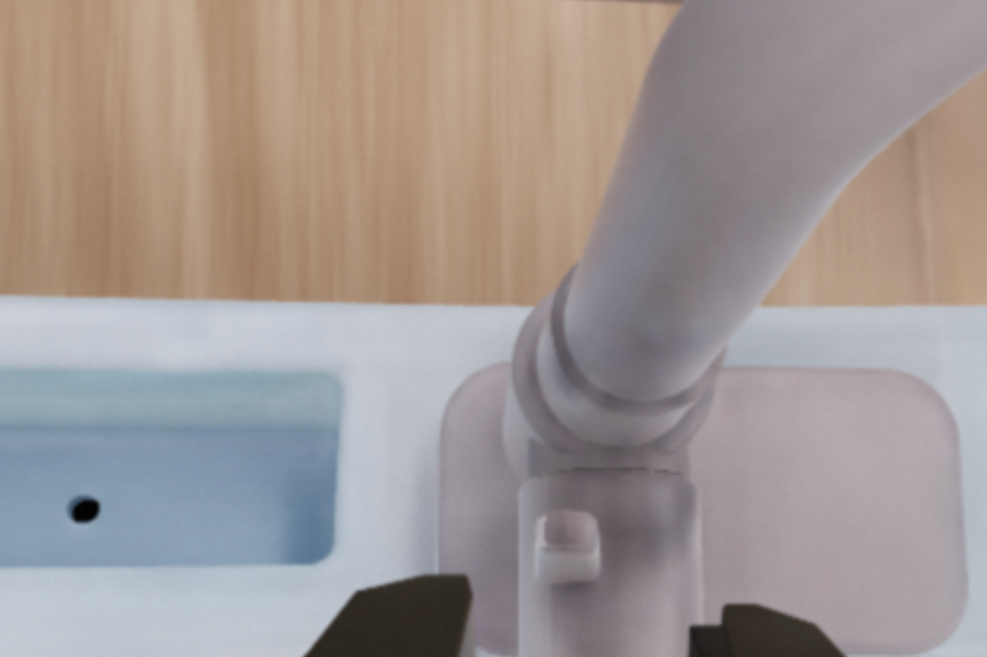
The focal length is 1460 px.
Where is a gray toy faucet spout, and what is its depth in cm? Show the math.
Position in the image: (815, 104)
Edges: (682, 2), (852, 178)
Apparent size = √((852 - 682)² + (178 - 2)²) = 245 px
Actual size ≈ 1.8 cm
Depth = focal length × actual size / apparent size = 1460 × 1.8 / 245 = 10.7 cm
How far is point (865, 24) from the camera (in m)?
0.10
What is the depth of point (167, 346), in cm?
24.0
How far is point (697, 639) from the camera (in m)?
0.14
